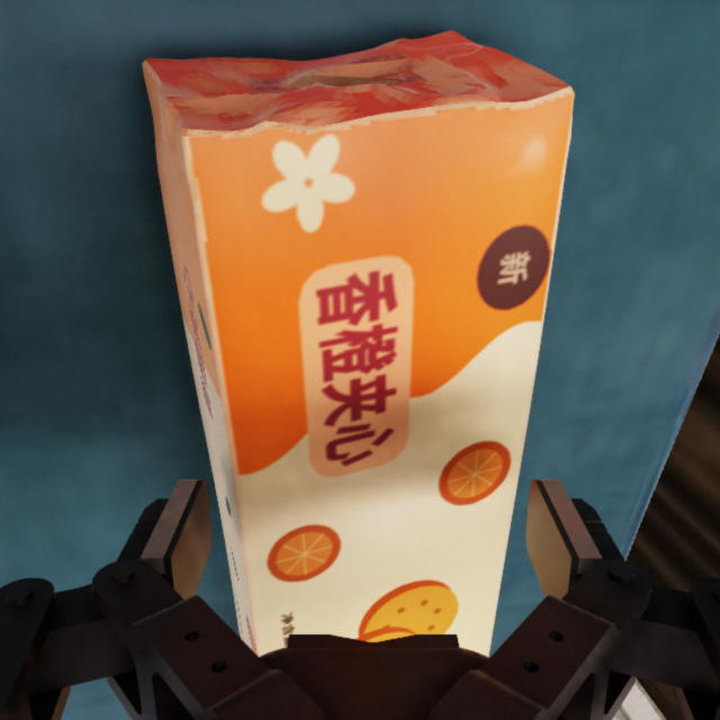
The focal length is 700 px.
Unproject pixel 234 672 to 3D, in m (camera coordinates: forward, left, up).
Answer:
(0.111, 0.020, -0.050)

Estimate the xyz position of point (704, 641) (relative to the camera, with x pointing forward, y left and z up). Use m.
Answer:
(0.129, -0.063, -0.052)

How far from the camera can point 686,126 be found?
0.238 m

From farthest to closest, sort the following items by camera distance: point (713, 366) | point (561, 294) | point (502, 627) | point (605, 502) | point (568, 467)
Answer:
1. point (713, 366)
2. point (502, 627)
3. point (605, 502)
4. point (568, 467)
5. point (561, 294)

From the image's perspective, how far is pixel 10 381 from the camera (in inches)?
8.01

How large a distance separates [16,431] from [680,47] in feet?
0.778

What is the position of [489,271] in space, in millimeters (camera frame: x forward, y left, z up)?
(166, -31, 21)

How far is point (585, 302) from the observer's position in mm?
265

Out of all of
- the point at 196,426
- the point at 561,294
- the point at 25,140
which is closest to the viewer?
the point at 25,140

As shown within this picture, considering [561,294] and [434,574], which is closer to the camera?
[434,574]

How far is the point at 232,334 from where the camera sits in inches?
5.95

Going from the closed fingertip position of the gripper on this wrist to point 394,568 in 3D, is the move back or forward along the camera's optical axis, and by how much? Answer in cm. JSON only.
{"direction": "forward", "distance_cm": 2.1}

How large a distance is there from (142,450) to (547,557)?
5.28 inches

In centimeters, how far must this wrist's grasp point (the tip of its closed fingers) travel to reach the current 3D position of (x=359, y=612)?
4.9

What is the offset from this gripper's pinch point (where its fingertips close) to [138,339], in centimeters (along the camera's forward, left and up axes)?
(1.6, 6.9, 4.4)

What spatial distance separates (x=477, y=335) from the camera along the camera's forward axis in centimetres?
17.5

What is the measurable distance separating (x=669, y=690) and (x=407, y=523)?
0.534 meters

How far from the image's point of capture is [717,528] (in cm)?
60.6

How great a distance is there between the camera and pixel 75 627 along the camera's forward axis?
136mm

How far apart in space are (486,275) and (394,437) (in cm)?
4.9

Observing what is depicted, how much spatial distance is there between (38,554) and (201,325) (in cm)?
12.9

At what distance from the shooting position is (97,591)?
0.452ft

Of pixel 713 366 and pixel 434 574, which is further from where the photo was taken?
pixel 713 366

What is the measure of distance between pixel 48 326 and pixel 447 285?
11.4cm

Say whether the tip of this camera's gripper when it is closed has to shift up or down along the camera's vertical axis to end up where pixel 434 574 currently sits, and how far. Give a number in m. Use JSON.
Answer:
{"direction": "down", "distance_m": 0.030}

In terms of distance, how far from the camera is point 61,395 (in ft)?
0.693

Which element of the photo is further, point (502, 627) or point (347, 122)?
point (502, 627)
